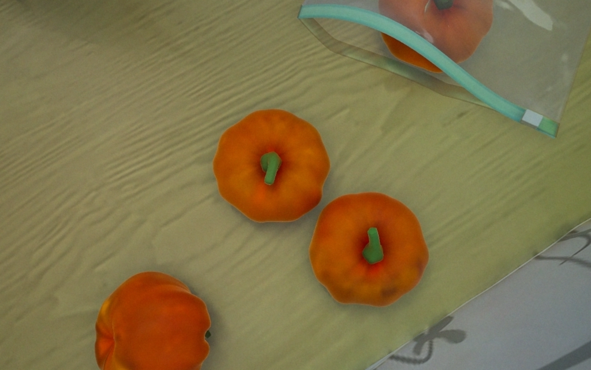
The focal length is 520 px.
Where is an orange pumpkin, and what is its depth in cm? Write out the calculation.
Pixel: (363, 259)
Endpoints: (310, 243), (428, 254)
Apparent size = sqrt((428 - 310)**2 + (254 - 243)**2) = 119 px
Actual size ~ 8.1 cm
Depth = focal length * actual size / apparent size = 520 * 8.1 / 119 = 35.4 cm
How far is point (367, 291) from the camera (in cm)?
34.7
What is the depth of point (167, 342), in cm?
32.2
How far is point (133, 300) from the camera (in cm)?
33.0
